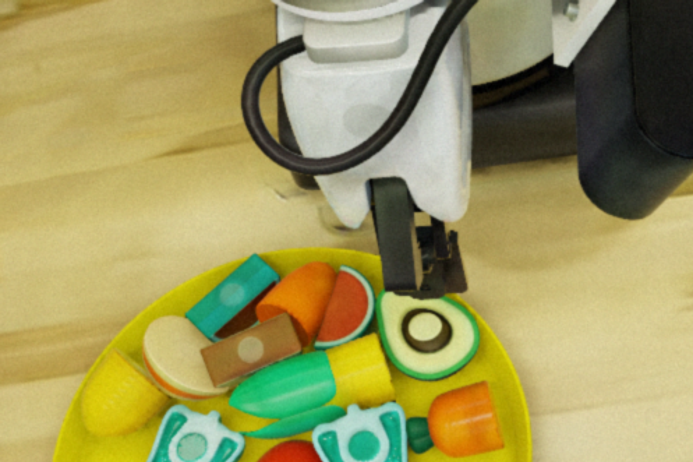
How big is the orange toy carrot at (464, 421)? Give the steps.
Actual size: about 4.8 cm
Edges: (407, 436), (498, 413)
Size in the image = sqrt((498 - 407)^2 + (436 - 413)^2) = 94 px
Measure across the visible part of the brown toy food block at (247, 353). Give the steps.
Actual size: about 5.0 cm
Edges: (208, 371), (296, 333)
Size in the image = sqrt((296 - 208)^2 + (371 - 333)^2) = 96 px
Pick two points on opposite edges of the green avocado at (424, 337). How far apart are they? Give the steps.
Actual size: about 5.3 cm
Edges: (379, 332), (479, 344)
Size in the image = sqrt((479 - 379)^2 + (344 - 332)^2) = 101 px
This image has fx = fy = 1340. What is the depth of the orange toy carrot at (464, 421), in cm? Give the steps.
Distance from the camera = focal length * actual size / size in the image = 1340 * 4.8 / 94 = 68.4 cm
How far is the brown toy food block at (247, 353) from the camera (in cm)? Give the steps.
Distance from the camera = focal length * actual size / size in the image = 1340 * 5.0 / 96 = 69.8 cm
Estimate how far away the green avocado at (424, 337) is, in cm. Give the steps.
Distance from the camera = focal length * actual size / size in the image = 1340 * 5.3 / 101 = 70.3 cm
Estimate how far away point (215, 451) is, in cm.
68.9
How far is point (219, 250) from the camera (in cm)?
77.7
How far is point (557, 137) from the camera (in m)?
0.74
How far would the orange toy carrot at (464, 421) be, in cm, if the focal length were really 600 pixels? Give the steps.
Distance from the camera = focal length * actual size / size in the image = 600 * 4.8 / 94 = 30.6 cm
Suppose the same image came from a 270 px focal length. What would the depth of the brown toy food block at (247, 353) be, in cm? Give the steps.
Distance from the camera = focal length * actual size / size in the image = 270 * 5.0 / 96 = 14.1 cm
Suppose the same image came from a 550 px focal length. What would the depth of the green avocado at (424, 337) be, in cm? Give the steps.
Distance from the camera = focal length * actual size / size in the image = 550 * 5.3 / 101 = 28.9 cm
